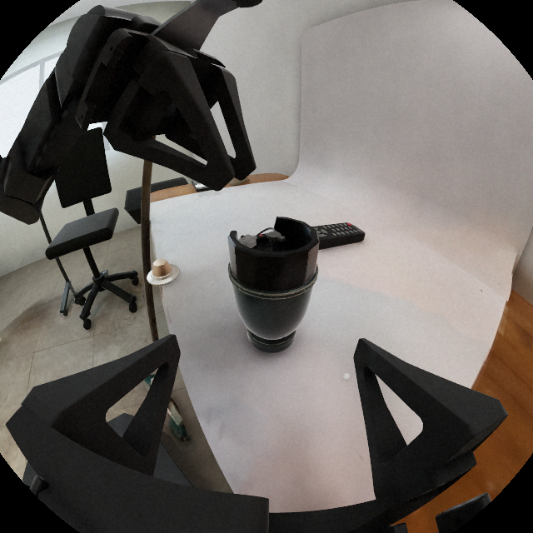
1. Question for the scene: gripper goes 24 cm ahead in its facing direction — is the copper-gold truncated cone still beyond it?
[a] No [b] Yes
a
2. Question for the scene: gripper goes 10 cm ahead in its facing direction — is the black remote control still beyond it?
[a] No [b] Yes
b
3. Question for the scene: gripper goes 20 cm ahead in its facing direction — is the long thin pole @ (146,215) still beyond it?
[a] Yes [b] No
a
4. Question for the scene: gripper goes 1.4 cm ahead in its facing direction — is the glass container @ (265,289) still beyond it?
[a] No [b] Yes
b
5. Question for the scene: gripper goes 6 cm ahead in its facing direction — is point (387,313) still beyond it?
[a] Yes [b] No
a
6. Question for the scene: gripper goes 6 cm ahead in its facing direction — is point (186,29) still beyond it?
[a] Yes [b] No
b
7. In 3D, how far are the fingertips from point (285,361)?
[a] 80 cm [b] 37 cm [c] 8 cm [d] 17 cm
c
8. For the tool to point directly at the long thin pole @ (146,215), does it move up or down in the camera picture?
[a] down [b] up
b
